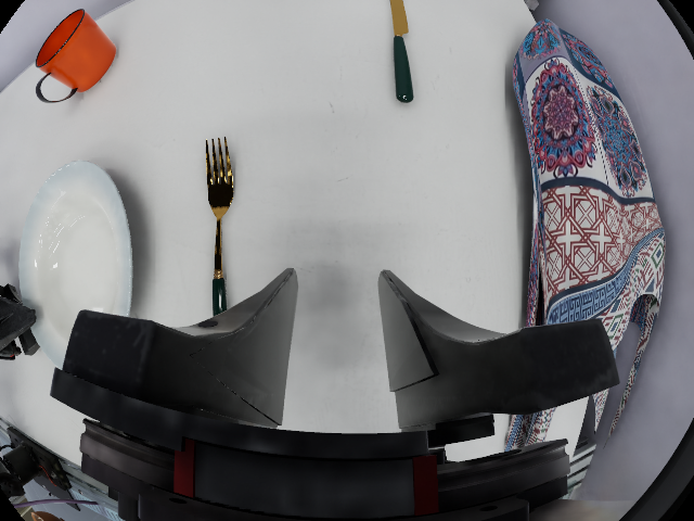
Q: Distance of the knife located at x=402, y=80 from the lens, in cm?
A: 21.9 centimeters.
Q: How far off is the orange mug located at x=98, y=53 from whoever took this picture, in cm?
A: I'd estimate 18.5 centimeters.
Q: From the fork located at x=220, y=194, how far is the orange mug located at x=98, y=53, in cm?
A: They're about 28.1 centimeters apart.
Q: Find the depth of pixel x=361, y=64. Use cm.
A: Around 22.9 centimeters.
Q: Tell me if the fork located at x=220, y=194 is nearer to the camera than 10 centimeters.
A: Nope
Q: How far is the knife located at x=402, y=80 from pixel x=386, y=140, in cm?
A: Straight line: 6.2 centimeters.
Q: Give me the depth of pixel x=386, y=140. Use cm.
A: I'd estimate 22.8 centimeters.
